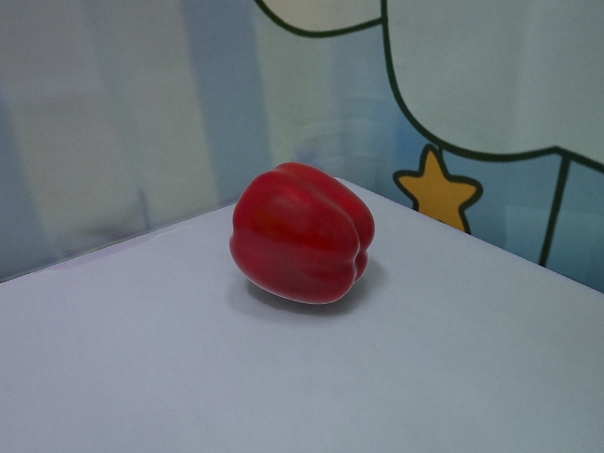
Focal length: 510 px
Need depth of the red pepper located at <327, 240> from the camera.

About 28.2 centimetres.

distance from camera to the surface at <357, 204>?

About 30.3 centimetres.

What's the camera depth reading for the surface at <278, 246>?

About 28.6 centimetres.

does the surface at <359, 220> exceed 70 centimetres in distance from the camera

No.

